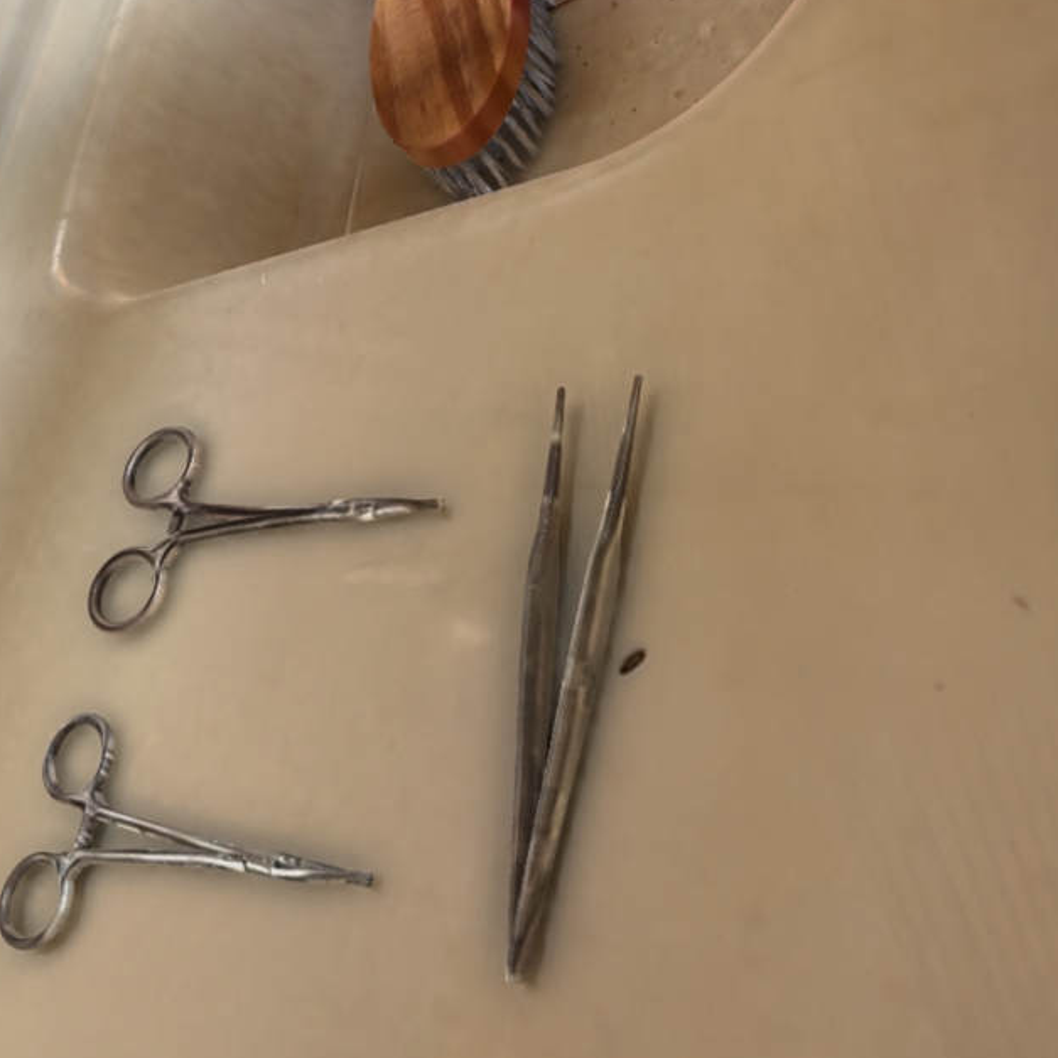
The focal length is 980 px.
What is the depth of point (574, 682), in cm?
18.2
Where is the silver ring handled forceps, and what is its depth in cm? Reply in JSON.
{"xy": [282, 868], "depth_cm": 21.4}
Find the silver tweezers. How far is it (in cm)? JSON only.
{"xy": [596, 599], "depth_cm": 18.7}
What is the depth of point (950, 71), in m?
0.191
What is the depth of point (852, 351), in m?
0.184
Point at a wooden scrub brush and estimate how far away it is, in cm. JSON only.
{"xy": [451, 97], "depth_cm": 37.9}
